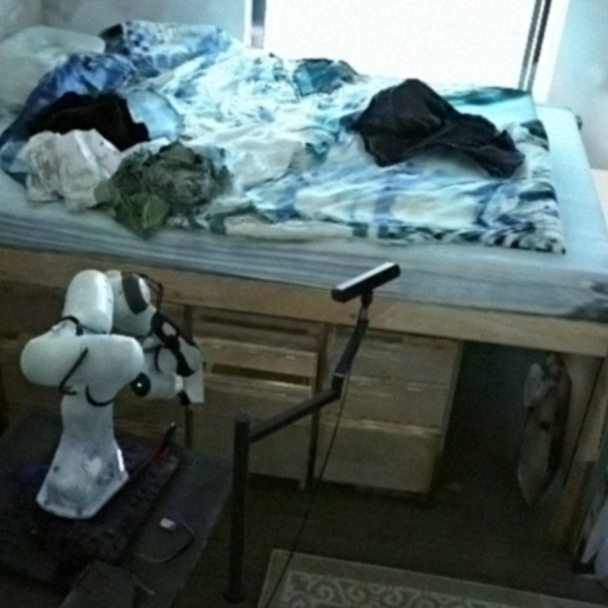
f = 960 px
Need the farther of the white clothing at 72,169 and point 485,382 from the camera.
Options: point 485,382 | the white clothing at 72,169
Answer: point 485,382
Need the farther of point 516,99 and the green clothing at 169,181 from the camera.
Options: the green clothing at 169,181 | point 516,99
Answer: point 516,99
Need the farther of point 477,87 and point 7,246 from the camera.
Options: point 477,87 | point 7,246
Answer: point 477,87
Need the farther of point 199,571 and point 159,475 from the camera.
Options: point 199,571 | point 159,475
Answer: point 199,571
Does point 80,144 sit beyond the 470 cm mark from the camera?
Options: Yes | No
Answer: No
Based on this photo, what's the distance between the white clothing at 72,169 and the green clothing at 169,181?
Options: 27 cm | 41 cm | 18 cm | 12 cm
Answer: 27 cm
